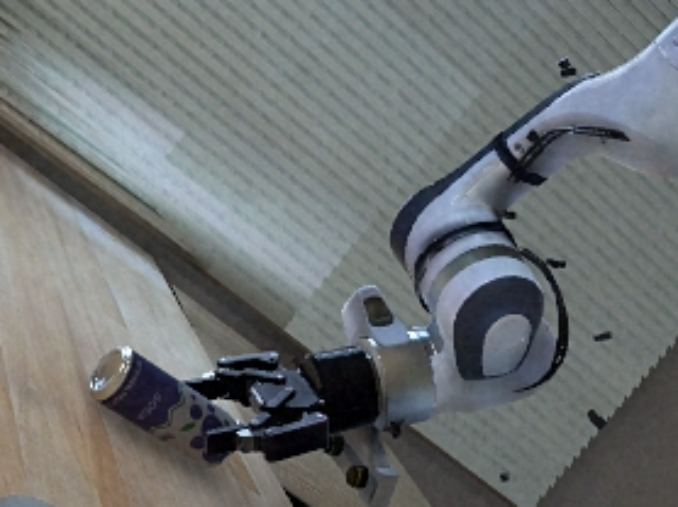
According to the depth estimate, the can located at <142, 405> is 1.20 metres from the camera.
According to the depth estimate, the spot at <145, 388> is 1.20 metres from the camera.
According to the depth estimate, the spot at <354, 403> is 1.26 metres from the camera.
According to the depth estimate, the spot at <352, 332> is 1.33 metres from the camera.
